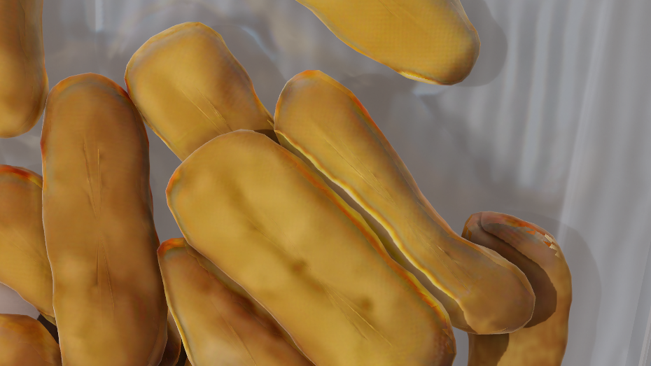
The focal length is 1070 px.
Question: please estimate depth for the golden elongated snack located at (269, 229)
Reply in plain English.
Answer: 374mm from the camera.

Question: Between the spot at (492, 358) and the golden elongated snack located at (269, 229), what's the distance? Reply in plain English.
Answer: 104mm

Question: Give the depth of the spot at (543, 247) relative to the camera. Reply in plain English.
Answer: 405mm.

